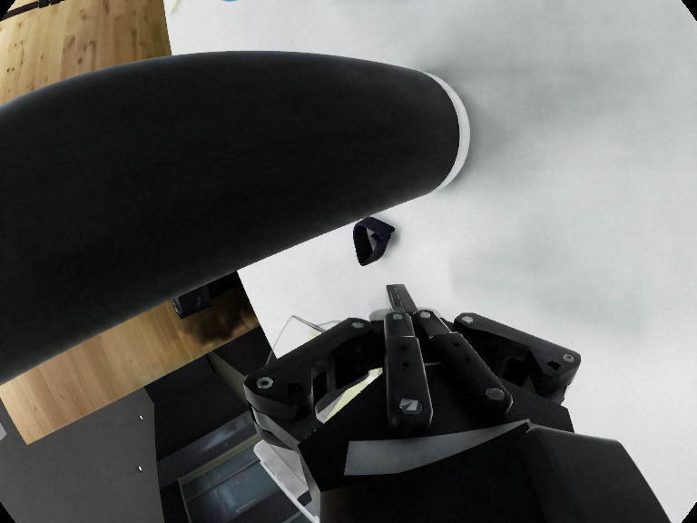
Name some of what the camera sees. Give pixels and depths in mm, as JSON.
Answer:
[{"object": "black clip", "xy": [378, 226], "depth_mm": 192}, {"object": "black water bottle", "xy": [138, 142], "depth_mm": 42}]

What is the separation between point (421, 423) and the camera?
64 mm

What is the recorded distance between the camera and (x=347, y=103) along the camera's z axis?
7.5 centimetres

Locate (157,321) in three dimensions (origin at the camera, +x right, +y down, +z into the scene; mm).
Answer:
(-1189, 376, 1521)

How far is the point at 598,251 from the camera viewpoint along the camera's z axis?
3.98 inches

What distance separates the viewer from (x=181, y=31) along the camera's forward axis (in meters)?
0.36

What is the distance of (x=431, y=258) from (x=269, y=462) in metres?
0.23

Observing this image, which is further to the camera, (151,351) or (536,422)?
(151,351)

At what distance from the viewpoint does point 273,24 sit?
0.20 metres

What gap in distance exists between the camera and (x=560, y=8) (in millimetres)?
68

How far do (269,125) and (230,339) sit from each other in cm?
198.3

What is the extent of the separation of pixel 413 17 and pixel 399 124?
0.10m

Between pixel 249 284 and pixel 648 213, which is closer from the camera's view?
pixel 648 213

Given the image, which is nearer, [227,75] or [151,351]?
[227,75]

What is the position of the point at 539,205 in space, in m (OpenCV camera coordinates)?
(0.092, -0.027, 0.118)

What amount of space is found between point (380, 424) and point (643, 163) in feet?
0.47

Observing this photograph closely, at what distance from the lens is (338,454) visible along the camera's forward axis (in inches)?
2.44

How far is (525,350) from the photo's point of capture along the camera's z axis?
0.10 m
